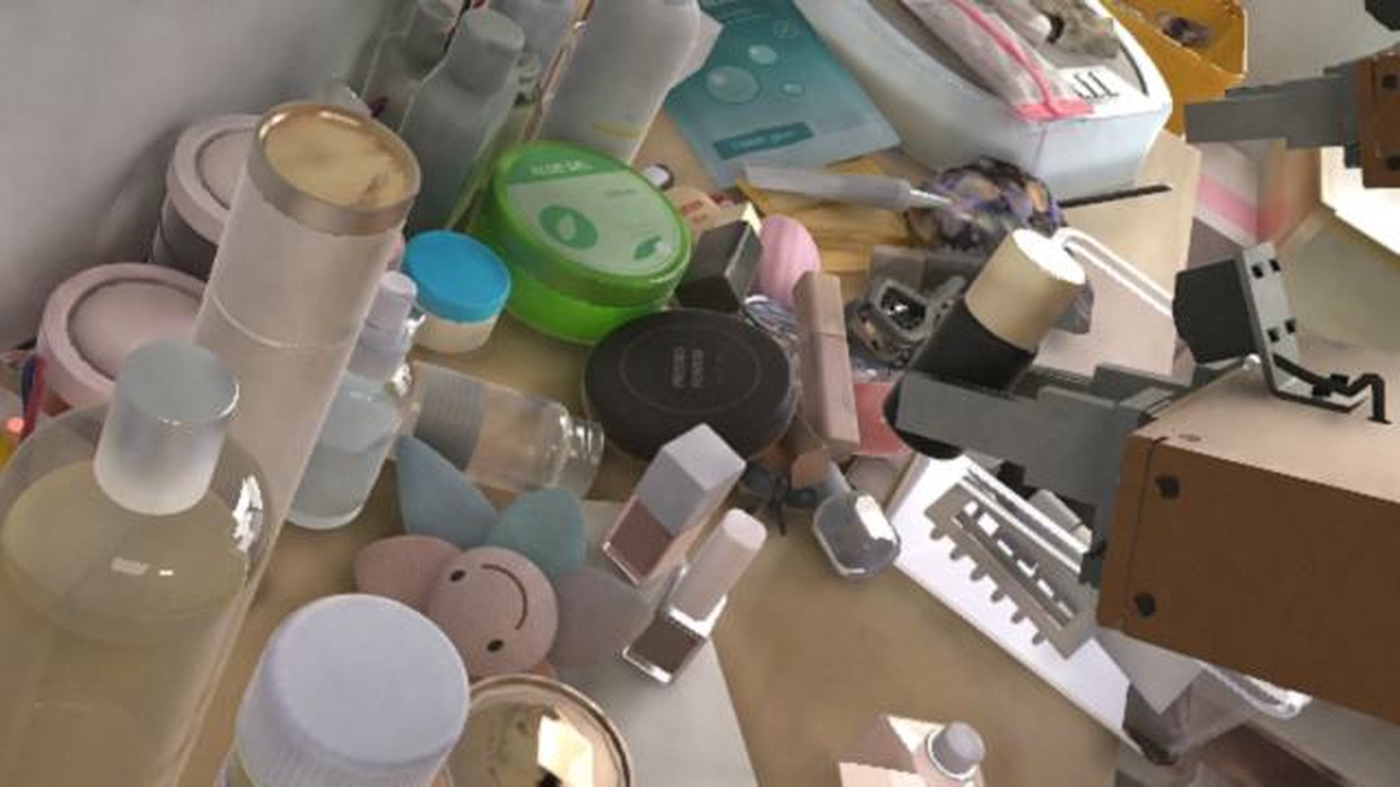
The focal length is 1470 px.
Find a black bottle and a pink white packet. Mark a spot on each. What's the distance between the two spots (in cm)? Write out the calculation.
Black bottle: pixel (950, 359), depth ≈ 39.8 cm
Pink white packet: pixel (1018, 84), depth ≈ 91.6 cm
Gap in the image plane ≈ 22.6 cm
Depth gap = 91.6 - 39.8 = 51.8 cm
Straight-line distance = sqrt(gap in the image plane^2 + depth gap^2) = sqrt(22.6^2 + 51.8^2) = 56.5 cm
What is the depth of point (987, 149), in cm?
92.6
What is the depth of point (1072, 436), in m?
0.370
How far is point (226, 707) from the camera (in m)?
0.471
